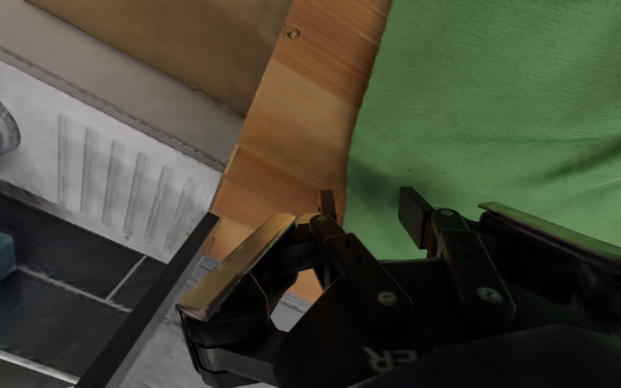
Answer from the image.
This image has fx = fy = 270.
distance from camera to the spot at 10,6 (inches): 8.7
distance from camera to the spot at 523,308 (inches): 2.9
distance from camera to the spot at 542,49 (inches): 5.2
